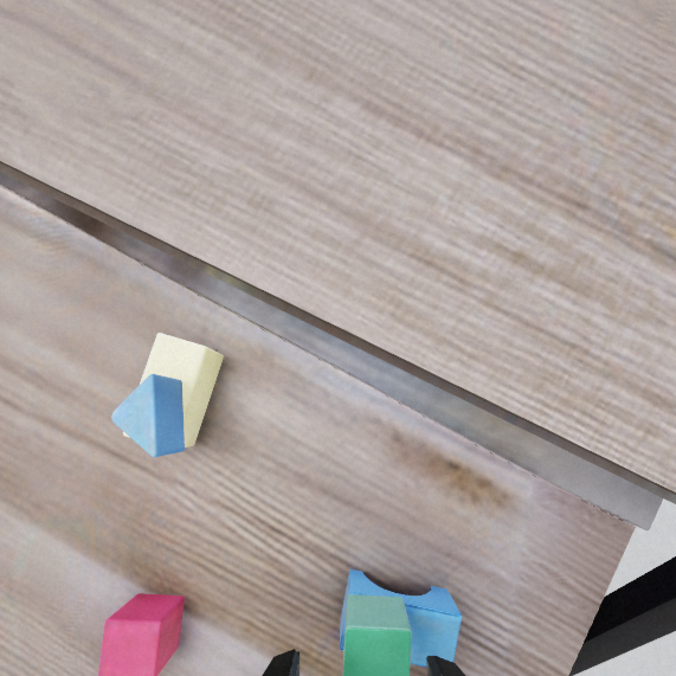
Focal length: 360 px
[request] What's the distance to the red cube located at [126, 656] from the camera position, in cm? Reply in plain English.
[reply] Measured from the camera, the red cube located at [126, 656] is 16.9 centimetres away.
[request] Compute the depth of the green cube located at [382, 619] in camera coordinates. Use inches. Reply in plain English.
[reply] The z-distance from the camera to the green cube located at [382, 619] is 5.8 inches.
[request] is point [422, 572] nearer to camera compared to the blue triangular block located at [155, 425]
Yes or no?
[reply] no
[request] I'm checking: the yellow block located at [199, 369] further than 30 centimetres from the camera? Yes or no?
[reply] no
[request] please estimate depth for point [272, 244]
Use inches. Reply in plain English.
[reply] The camera is separated from point [272, 244] by 4.1 inches.
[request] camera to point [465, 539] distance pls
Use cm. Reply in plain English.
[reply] From where the picture was taken, point [465, 539] is about 20.2 centimetres away.
